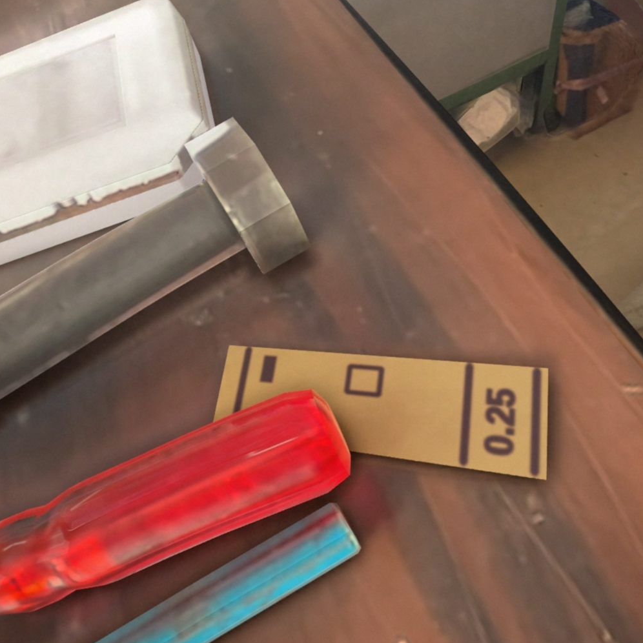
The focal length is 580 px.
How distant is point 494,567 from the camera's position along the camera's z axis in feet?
0.490

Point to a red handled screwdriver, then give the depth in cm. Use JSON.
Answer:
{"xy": [303, 451], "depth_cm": 14.5}

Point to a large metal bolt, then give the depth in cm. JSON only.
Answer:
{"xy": [274, 229], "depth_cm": 17.6}

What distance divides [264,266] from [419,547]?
0.094 metres

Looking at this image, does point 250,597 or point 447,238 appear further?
point 447,238

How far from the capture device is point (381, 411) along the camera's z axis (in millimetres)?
171

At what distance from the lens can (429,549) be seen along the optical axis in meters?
0.154

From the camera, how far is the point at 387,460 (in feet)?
0.550

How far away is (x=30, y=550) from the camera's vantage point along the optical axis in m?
0.148

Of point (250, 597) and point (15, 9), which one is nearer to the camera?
point (250, 597)

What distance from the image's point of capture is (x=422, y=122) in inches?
8.98

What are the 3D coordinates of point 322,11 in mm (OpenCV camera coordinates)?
(0, -146, 274)

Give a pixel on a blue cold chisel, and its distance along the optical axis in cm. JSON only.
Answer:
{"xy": [150, 636], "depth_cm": 14.4}

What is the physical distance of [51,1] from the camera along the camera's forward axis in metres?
0.327

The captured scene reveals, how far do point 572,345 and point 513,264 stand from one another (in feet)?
0.109

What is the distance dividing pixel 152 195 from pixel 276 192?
7.7 cm

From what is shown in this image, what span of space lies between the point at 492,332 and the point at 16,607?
0.504ft

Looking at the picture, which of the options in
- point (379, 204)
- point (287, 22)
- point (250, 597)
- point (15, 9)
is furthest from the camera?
point (15, 9)

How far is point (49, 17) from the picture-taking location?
319 millimetres

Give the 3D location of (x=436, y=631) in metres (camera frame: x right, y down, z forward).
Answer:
(0.029, 0.078, 0.145)
